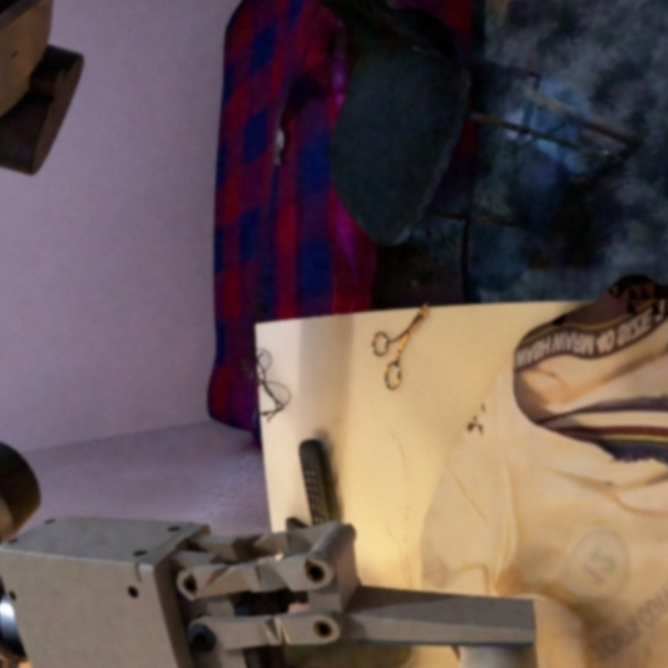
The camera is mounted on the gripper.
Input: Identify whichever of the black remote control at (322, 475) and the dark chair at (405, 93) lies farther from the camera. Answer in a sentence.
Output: The dark chair is deeper.
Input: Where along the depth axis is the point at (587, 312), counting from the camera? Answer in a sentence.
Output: I'd say 303 mm.
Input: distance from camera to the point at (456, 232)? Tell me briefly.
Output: Depth: 1435 mm.
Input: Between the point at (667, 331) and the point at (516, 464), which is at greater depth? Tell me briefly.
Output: Looks like the point at (516, 464).
